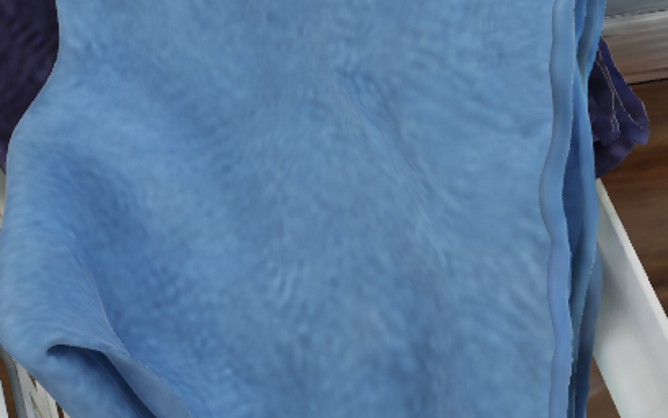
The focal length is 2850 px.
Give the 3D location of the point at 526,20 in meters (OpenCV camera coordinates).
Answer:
(0.027, -0.026, 0.398)

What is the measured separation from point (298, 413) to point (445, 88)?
5.6 centimetres

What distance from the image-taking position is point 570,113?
0.399 metres

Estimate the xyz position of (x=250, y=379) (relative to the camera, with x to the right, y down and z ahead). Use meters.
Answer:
(-0.012, 0.026, 0.426)

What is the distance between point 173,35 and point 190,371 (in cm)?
5.3

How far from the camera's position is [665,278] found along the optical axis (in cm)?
50.1

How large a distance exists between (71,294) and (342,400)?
43 millimetres

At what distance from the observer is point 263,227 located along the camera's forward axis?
42.6 cm

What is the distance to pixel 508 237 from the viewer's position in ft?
1.318

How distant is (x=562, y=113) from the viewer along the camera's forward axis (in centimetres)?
39.8

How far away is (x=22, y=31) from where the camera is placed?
46.5cm

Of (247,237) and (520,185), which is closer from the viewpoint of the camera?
(520,185)

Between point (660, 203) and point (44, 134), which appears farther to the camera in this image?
point (660, 203)

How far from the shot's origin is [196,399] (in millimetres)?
423

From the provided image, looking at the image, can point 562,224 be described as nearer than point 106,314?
Yes

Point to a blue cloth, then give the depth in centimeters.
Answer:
(245, 333), 42.5 centimeters

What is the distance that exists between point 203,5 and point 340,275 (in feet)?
0.163

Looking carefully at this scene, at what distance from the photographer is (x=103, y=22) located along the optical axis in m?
0.448
